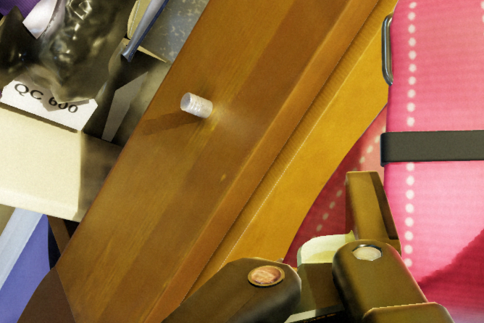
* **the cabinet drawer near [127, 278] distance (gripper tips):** 334 mm
